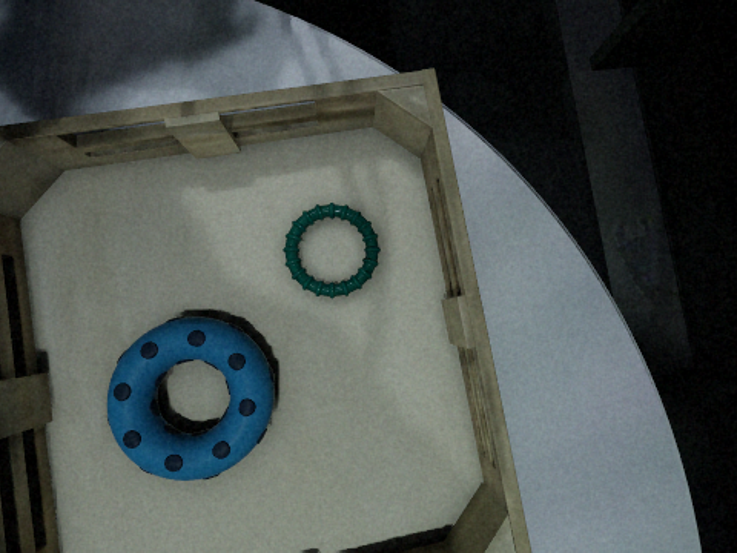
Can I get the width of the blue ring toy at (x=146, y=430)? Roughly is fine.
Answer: I'd put it at 9 centimetres.
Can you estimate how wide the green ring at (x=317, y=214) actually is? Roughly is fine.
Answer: Maybe 6 centimetres.
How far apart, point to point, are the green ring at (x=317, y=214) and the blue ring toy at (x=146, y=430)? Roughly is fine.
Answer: Somewhere around 16 centimetres.
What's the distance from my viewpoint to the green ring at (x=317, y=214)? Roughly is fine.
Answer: Roughly 30 centimetres from the viewpoint.
